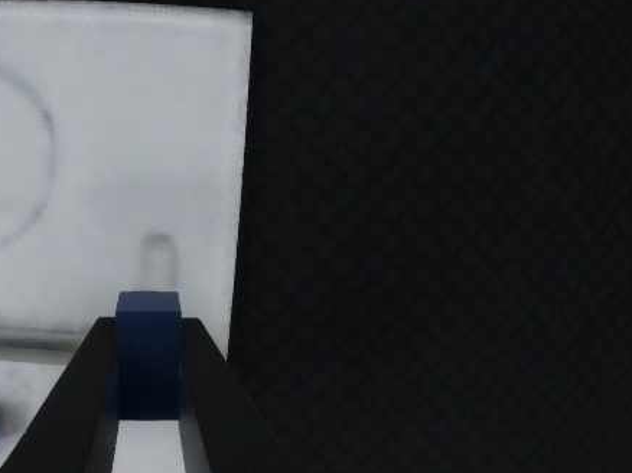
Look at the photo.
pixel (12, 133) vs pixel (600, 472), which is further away Pixel (600, 472)
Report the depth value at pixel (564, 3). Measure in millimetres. Approximately 234 mm
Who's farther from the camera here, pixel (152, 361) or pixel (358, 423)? Pixel (358, 423)
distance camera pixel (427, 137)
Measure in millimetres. Approximately 226 mm
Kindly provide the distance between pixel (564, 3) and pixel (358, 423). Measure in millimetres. Approximately 173 mm
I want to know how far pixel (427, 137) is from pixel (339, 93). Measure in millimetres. Approximately 34 mm
